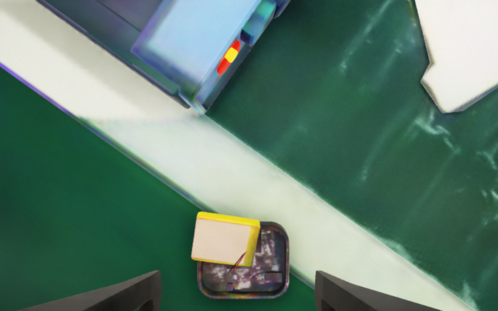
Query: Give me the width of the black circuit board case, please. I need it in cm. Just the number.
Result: 5.3
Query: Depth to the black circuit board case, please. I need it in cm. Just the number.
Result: 18.4
